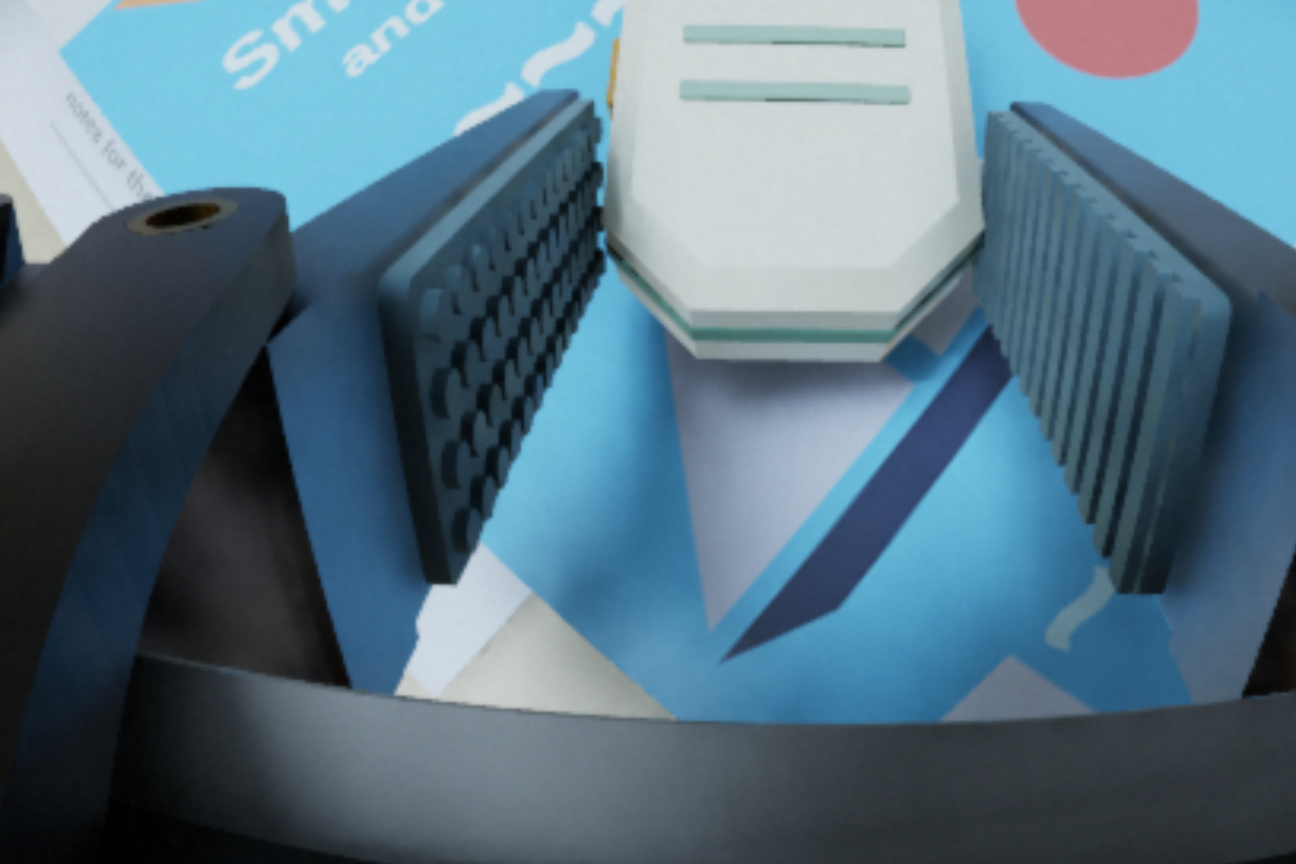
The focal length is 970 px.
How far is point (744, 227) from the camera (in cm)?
10.0
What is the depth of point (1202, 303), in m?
0.05
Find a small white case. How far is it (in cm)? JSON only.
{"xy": [814, 220], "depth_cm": 10.1}
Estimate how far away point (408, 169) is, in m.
0.07
